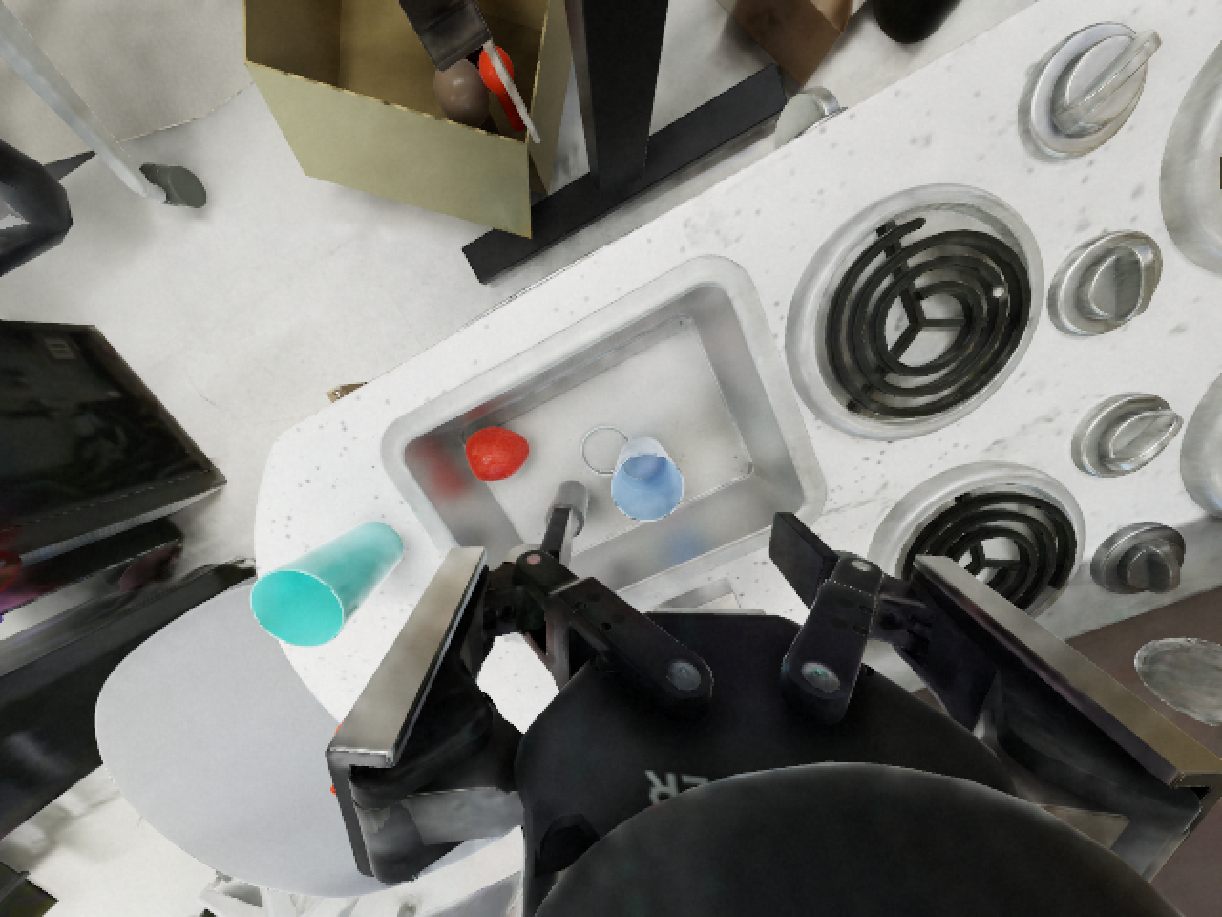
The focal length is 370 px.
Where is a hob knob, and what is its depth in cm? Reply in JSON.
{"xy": [1123, 440], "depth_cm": 21.6}
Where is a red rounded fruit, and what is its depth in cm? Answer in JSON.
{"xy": [501, 447], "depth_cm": 26.8}
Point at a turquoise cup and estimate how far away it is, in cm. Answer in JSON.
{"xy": [291, 589], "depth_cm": 21.0}
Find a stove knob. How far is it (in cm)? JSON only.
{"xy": [1108, 77], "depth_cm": 16.4}
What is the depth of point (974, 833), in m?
0.030
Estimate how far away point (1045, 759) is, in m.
0.062
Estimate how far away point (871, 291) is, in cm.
18.9
